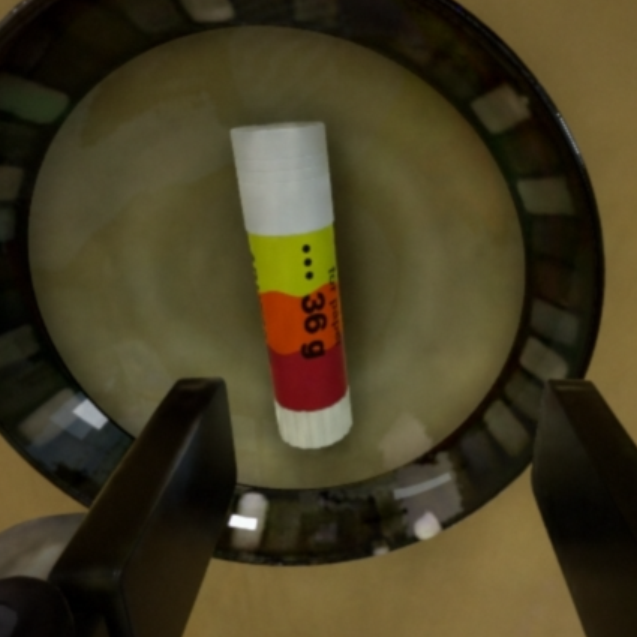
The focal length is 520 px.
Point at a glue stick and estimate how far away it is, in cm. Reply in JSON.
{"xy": [309, 317], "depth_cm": 17.5}
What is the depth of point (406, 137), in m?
0.172
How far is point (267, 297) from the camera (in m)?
0.174
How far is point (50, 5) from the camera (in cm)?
12.2
